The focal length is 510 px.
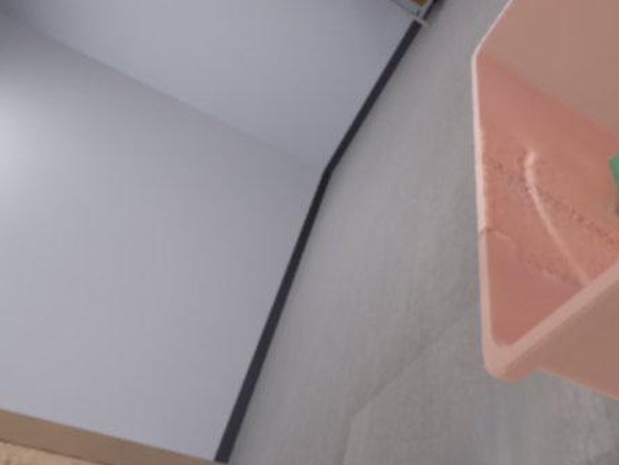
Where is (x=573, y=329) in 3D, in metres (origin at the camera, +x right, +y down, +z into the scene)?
(0.127, 0.046, 0.220)

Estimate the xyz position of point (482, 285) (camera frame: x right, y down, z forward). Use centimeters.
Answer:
(11.6, 3.4, 31.5)

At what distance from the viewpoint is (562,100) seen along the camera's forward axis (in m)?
0.576

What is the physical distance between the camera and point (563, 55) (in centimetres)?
54.3

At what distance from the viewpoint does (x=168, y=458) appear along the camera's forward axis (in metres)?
0.613

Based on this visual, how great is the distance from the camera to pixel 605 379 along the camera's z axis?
0.256 metres

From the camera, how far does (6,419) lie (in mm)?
594

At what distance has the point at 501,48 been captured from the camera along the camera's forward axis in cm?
56.2

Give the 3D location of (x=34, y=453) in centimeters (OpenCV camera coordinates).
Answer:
(-23.5, 20.1, 57.9)

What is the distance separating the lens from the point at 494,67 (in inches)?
22.25

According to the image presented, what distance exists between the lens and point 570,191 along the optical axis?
43.5 cm

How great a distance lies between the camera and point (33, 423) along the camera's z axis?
599mm
